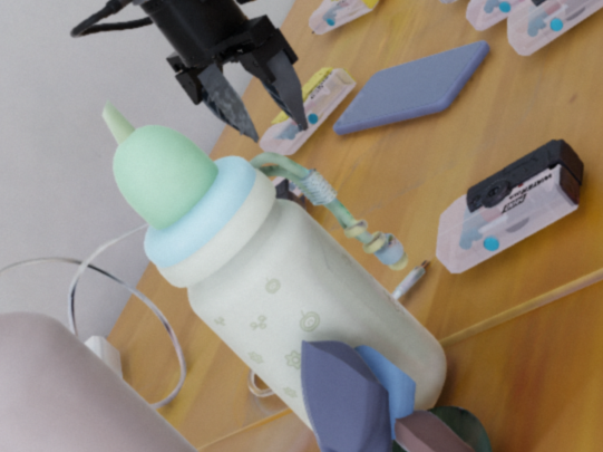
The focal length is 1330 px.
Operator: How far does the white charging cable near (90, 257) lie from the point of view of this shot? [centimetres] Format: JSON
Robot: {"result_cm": 91.4}
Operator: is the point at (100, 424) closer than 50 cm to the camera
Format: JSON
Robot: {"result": false}
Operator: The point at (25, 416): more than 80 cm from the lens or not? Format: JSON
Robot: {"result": false}
